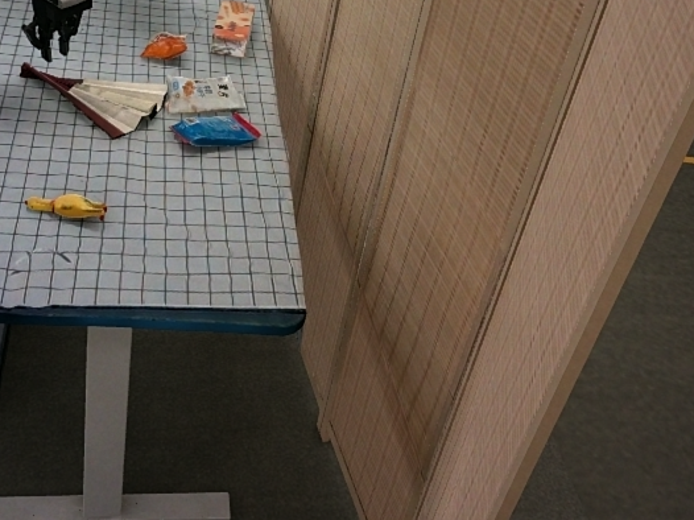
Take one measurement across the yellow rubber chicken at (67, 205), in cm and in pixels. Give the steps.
Actual size ~ 14.7 cm
Edges: (25, 202), (106, 208)
Size in pixels = sqrt((106 - 25)**2 + (208 - 202)**2) = 81 px
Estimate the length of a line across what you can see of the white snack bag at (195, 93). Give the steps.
Actual size ~ 16.6 cm
Edges: (166, 95), (239, 92)
Size in pixels = sqrt((239 - 166)**2 + (95 - 92)**2) = 73 px
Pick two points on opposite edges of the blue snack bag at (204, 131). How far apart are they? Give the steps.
Actual size ~ 17.2 cm
Edges: (175, 135), (254, 127)
Size in pixels = sqrt((254 - 175)**2 + (135 - 127)**2) = 79 px
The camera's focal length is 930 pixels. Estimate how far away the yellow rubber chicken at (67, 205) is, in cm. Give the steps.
Distance from the camera = focal length * actual size / size in pixels = 930 * 14.7 / 81 = 168.8 cm
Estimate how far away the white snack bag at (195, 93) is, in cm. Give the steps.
Distance from the camera = focal length * actual size / size in pixels = 930 * 16.6 / 73 = 211.5 cm
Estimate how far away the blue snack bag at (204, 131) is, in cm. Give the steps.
Distance from the camera = focal length * actual size / size in pixels = 930 * 17.2 / 79 = 202.5 cm
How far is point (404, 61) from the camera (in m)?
1.780
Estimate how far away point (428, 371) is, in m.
1.764
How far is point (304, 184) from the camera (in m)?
2.448
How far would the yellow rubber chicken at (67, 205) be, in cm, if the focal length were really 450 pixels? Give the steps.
Distance from the camera = focal length * actual size / size in pixels = 450 * 14.7 / 81 = 81.7 cm
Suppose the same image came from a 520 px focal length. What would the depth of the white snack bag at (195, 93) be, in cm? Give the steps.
Distance from the camera = focal length * actual size / size in pixels = 520 * 16.6 / 73 = 118.2 cm
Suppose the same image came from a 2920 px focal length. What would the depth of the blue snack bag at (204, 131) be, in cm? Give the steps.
Distance from the camera = focal length * actual size / size in pixels = 2920 * 17.2 / 79 = 635.7 cm
